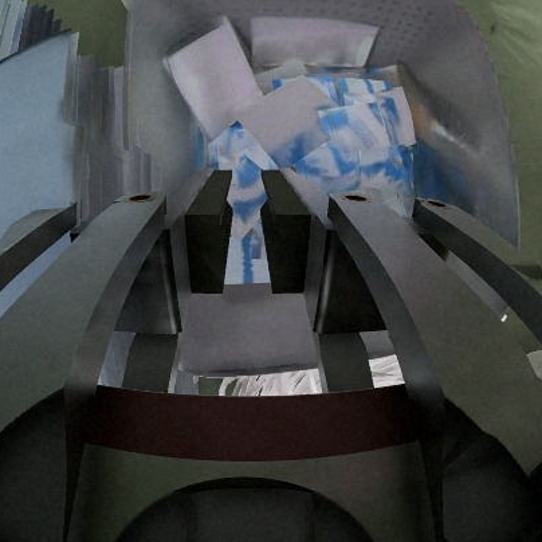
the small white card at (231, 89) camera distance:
11.1 cm
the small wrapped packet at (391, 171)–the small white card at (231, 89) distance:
8.2 cm
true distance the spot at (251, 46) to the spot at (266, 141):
4.5 cm
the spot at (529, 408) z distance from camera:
1.2 cm
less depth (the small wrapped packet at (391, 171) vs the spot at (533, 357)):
the small wrapped packet at (391, 171)
